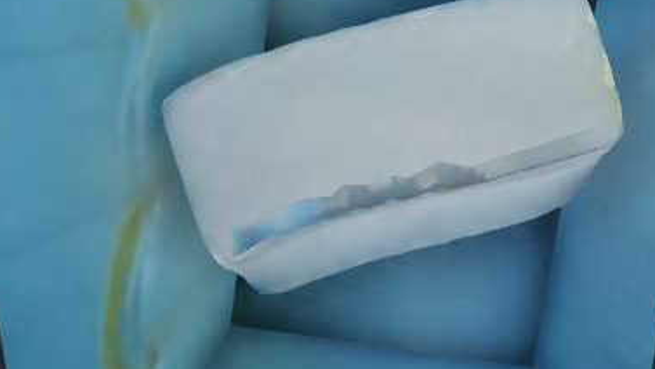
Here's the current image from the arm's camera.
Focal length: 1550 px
Compare the depth of the spot at [304, 307] and the spot at [424, 44]; which is closer to the camera? Looks like the spot at [424, 44].
Looking at this photo, what's the depth of the large white sponge block located at [263, 147]? (in inches) Maybe 6.3 inches.
What's the 3D distance the large white sponge block located at [263, 147] to the spot at [459, 72]? (in inches) Estimated: 0.9 inches.
More than 4 inches between the camera and the spot at [478, 281]? Yes.
Quick one: depth of the spot at [478, 220]? (in inches) Roughly 7.1 inches from the viewpoint.
distance camera the spot at [647, 335]
(in inches) Around 6.8 inches.
What's the distance from my viewpoint to the spot at [459, 72]? (in inches) Its depth is about 6.4 inches.
How far away does the spot at [581, 46] sit from the point where this was shot? (in inches) 6.4 inches from the camera.
